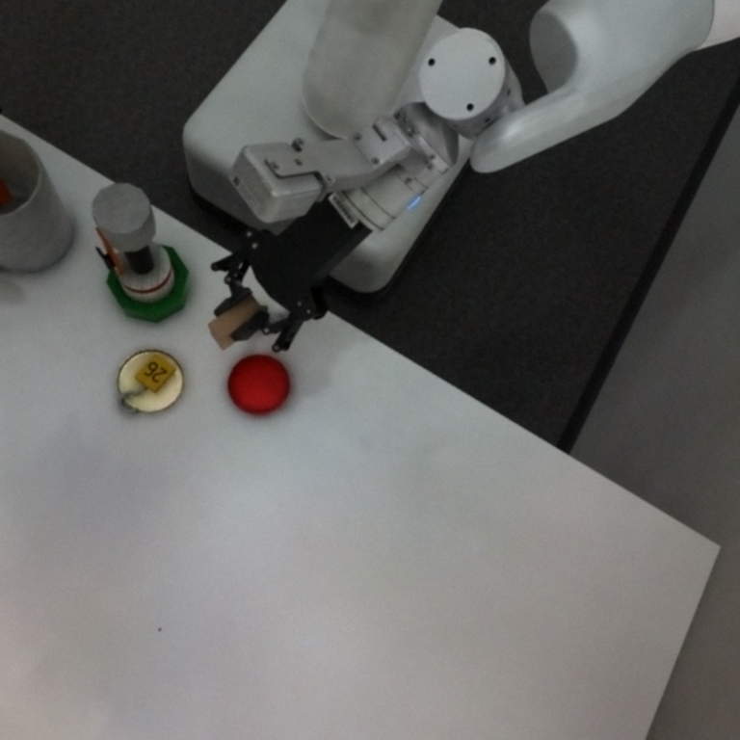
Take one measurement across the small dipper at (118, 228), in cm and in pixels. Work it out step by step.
True size ≈ 4.8 cm
Edge pixels: (97, 231), (155, 225)
Size in the image = √((155 − 97)² + (231 − 225)²) = 58 px
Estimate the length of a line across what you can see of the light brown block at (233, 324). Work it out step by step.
True size ≈ 4.8 cm
Edge pixels: (213, 338), (261, 306)
Size in the image = √((261 − 213)² + (338 − 306)²) = 58 px
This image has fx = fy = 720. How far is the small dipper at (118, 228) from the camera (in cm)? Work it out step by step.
Depth = focal length × true size ÷ size in the image = 720 × 4.8 ÷ 58 = 59.6 cm
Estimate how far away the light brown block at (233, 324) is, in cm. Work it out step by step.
Depth = focal length × true size ÷ size in the image = 720 × 4.8 ÷ 58 = 59.6 cm
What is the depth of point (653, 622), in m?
0.741
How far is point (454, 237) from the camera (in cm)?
166.7
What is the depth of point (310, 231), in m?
0.560
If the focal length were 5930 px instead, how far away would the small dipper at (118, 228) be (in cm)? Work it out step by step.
Depth = focal length × true size ÷ size in the image = 5930 × 4.8 ÷ 58 = 490.8 cm
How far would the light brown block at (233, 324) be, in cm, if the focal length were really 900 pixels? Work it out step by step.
Depth = focal length × true size ÷ size in the image = 900 × 4.8 ÷ 58 = 74.5 cm
